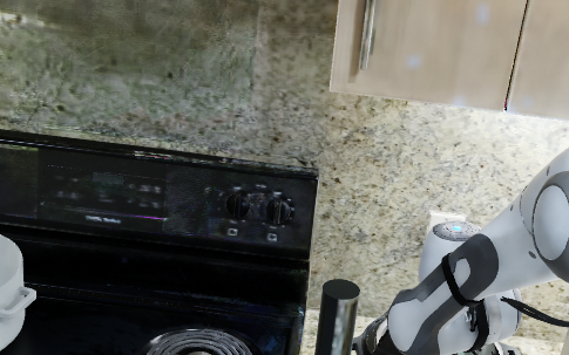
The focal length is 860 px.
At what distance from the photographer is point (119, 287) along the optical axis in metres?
1.643

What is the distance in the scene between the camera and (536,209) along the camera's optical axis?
31.12 inches

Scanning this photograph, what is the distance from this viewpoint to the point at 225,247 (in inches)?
61.84

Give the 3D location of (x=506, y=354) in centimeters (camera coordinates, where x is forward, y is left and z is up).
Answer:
(134.9, -35.4, -28.3)

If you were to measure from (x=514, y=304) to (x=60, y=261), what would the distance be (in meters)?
0.980

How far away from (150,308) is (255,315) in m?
0.196

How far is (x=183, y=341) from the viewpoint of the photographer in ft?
4.991

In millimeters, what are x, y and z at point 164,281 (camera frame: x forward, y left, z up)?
(1662, 230, -202)

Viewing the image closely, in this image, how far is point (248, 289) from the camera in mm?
1652

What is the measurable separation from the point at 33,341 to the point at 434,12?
2.902ft

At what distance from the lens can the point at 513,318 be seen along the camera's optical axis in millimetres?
1121

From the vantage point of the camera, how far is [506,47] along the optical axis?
1.174 metres

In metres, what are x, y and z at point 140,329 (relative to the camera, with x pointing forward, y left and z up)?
(1.558, 0.261, -0.276)

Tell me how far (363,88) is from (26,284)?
2.632 ft

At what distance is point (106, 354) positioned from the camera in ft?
4.878

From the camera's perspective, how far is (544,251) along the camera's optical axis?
0.776 meters

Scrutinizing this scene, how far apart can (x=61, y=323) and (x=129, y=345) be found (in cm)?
13.7

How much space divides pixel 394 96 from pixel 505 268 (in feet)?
1.174
